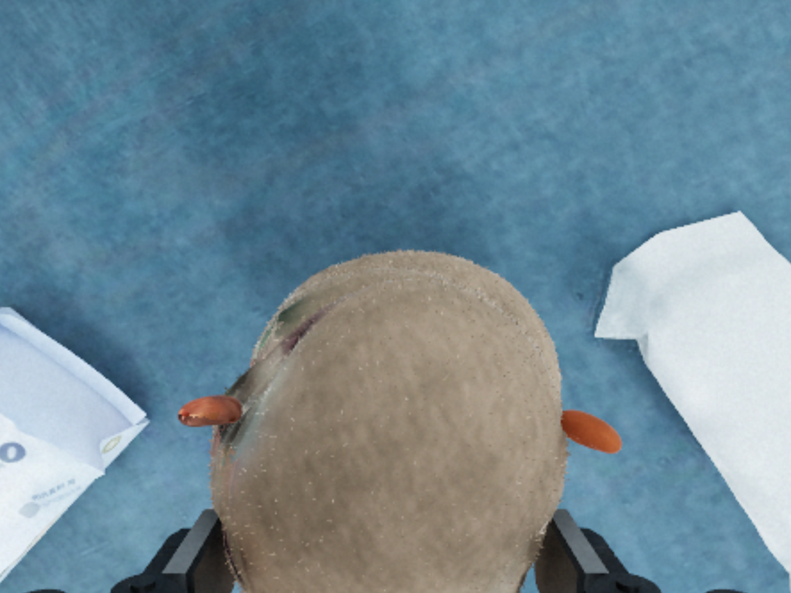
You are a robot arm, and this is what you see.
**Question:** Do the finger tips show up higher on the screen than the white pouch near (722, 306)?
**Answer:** no

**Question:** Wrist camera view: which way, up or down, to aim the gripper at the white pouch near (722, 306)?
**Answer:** up

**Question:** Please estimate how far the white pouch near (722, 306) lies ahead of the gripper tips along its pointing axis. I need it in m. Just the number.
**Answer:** 0.194

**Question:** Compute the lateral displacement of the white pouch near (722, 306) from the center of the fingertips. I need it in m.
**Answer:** 0.186 right

